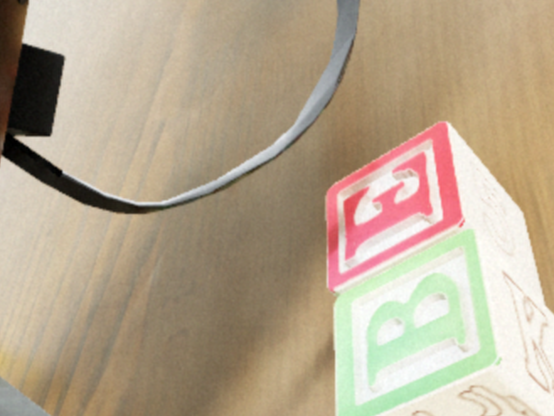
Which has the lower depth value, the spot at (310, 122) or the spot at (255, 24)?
spot at (310, 122)
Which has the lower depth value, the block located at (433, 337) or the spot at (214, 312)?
block located at (433, 337)
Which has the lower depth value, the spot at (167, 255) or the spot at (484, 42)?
spot at (484, 42)
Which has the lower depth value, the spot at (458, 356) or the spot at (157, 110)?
spot at (458, 356)
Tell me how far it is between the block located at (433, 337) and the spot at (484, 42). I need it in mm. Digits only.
120
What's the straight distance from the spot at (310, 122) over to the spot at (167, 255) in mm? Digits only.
150
